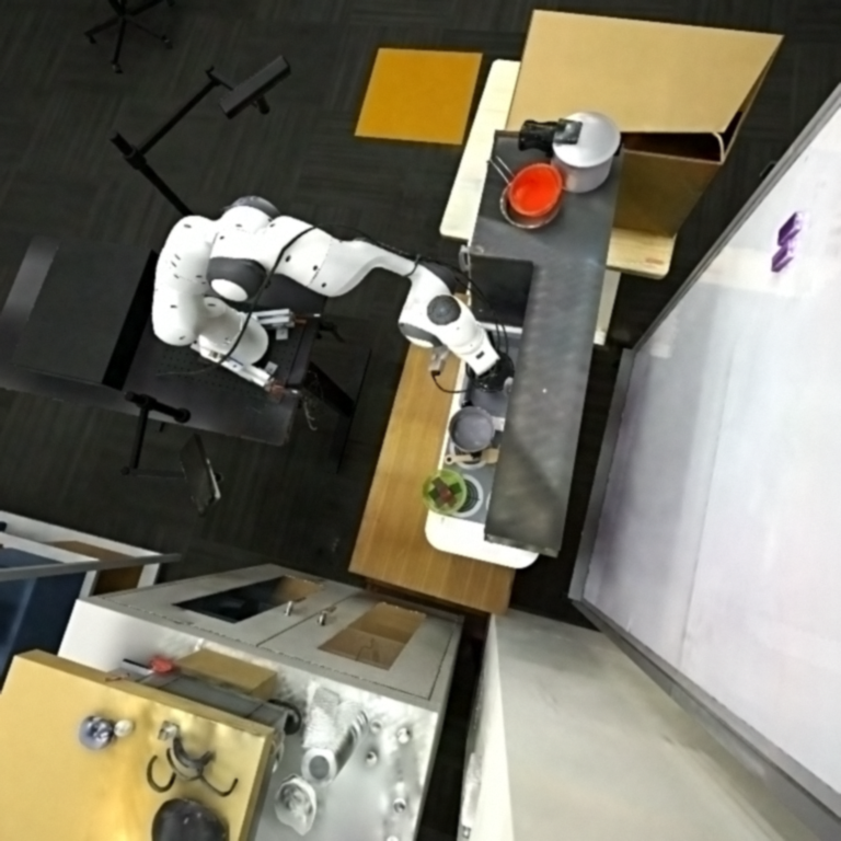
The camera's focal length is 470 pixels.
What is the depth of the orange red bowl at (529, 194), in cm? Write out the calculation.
Real span ≈ 11.1 cm
Opposite edges: (522, 214), (547, 164)
Span in pixels = √((547 − 522)² + (214 − 164)²) = 56 px
Distance from the camera = focal length × real span / span in pixels = 470 × 11.1 / 56 = 93.2 cm
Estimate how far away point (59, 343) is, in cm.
154.6
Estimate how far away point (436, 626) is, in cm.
171.8
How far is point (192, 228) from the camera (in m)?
0.914
